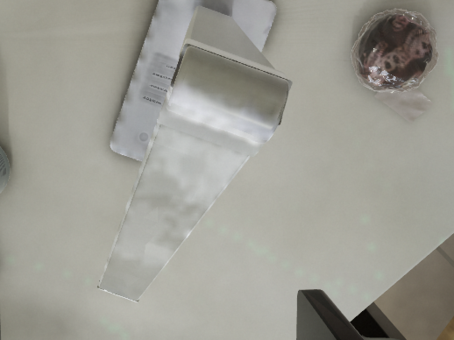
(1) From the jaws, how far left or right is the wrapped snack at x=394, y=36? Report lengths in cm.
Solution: Right 21.2 cm
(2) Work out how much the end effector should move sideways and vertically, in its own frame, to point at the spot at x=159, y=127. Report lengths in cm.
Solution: Right 0.3 cm / up 5.3 cm
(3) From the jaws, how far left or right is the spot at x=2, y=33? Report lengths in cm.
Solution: Left 14.2 cm
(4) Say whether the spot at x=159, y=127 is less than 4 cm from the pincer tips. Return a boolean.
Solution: False
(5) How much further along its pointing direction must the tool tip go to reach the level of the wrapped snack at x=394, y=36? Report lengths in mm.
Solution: 338 mm
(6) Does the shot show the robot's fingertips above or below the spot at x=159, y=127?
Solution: Below
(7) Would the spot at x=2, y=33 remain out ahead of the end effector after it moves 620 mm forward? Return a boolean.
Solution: False
